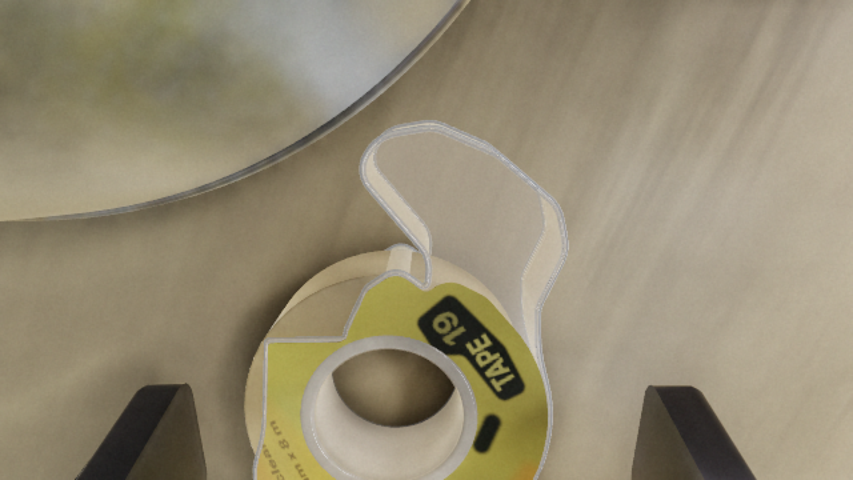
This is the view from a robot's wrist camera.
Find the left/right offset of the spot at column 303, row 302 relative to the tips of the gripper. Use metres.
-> left: 0.019m
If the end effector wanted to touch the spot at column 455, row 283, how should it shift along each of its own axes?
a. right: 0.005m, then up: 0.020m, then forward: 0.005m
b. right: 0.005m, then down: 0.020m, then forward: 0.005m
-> a. right: 0.005m, then up: 0.020m, then forward: 0.005m
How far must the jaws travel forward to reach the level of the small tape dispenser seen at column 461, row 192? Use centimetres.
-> 0.8cm
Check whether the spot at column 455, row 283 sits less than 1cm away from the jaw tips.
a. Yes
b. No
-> b. No
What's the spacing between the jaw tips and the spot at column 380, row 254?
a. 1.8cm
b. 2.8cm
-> b. 2.8cm
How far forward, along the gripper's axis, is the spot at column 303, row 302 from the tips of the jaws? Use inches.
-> 0.2in
